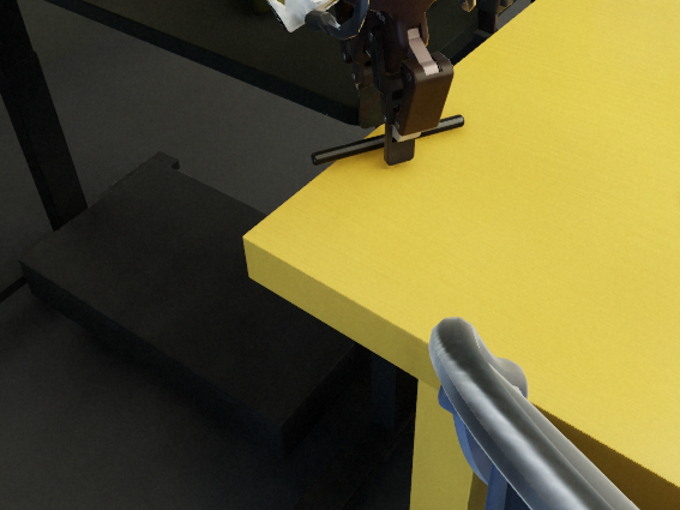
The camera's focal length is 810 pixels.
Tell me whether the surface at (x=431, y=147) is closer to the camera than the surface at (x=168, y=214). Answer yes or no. Yes
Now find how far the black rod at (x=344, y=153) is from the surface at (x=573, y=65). Looks like 22.7 cm.
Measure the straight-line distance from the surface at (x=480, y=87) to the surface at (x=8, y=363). Close to 138.9 cm.
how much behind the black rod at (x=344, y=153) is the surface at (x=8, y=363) The surface at (x=8, y=363) is 112.8 cm farther back.
